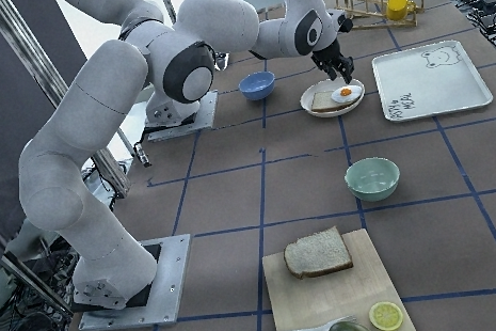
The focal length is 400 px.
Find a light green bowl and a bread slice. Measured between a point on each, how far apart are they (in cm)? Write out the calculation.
Light green bowl: at (370, 177), depth ≈ 98.7 cm
Bread slice: at (319, 246), depth ≈ 87.1 cm
Offset in the image plane ≈ 21.6 cm
Depth offset = 98.7 − 87.1 = 11.6 cm
Straight-line distance = √(offset in the image plane² + depth offset²) = √(21.6² + 11.6²) = 24.5 cm
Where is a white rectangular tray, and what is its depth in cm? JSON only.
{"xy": [456, 88], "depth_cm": 113.8}
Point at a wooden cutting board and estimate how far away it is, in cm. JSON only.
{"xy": [362, 288], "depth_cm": 78.3}
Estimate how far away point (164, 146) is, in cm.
143.0
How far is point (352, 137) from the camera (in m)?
1.138
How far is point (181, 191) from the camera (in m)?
1.214
